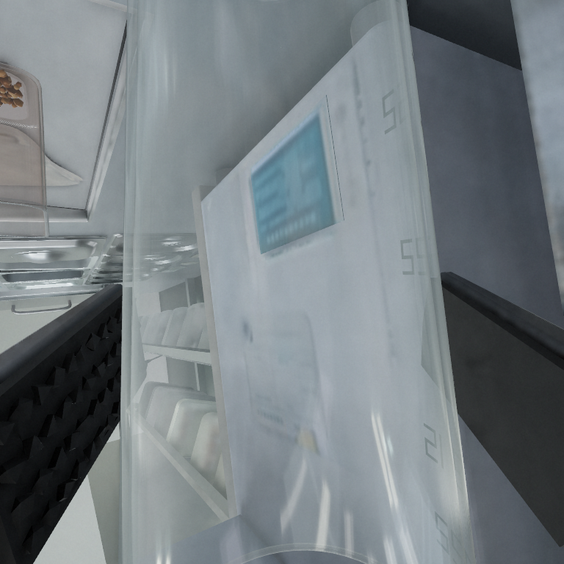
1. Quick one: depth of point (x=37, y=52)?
I'd estimate 19.3 cm.
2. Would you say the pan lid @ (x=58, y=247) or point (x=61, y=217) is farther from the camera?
I'd go with the pan lid @ (x=58, y=247).
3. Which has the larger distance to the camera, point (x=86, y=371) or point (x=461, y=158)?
Point (x=461, y=158) is further.
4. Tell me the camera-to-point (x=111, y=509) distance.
Estimated at 71.7 cm.
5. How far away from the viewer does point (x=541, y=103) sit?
Roughly 11.4 cm from the viewpoint.
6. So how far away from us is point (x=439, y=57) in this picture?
Looks like 15.9 cm.
